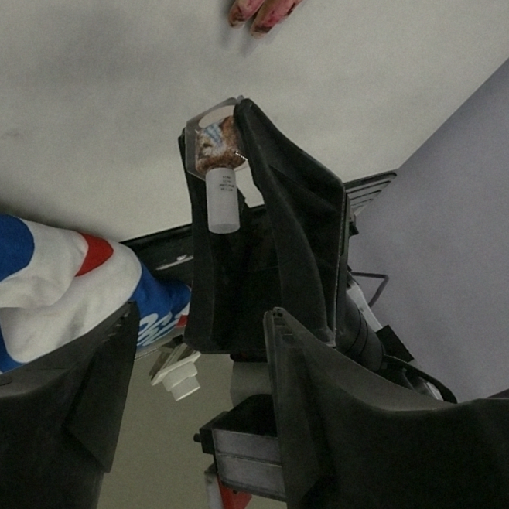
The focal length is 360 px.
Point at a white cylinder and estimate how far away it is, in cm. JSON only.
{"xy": [217, 193], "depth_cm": 18.2}
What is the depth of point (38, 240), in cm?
28.1
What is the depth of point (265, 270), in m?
0.216
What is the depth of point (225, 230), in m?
0.186
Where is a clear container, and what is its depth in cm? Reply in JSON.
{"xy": [221, 133], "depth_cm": 18.5}
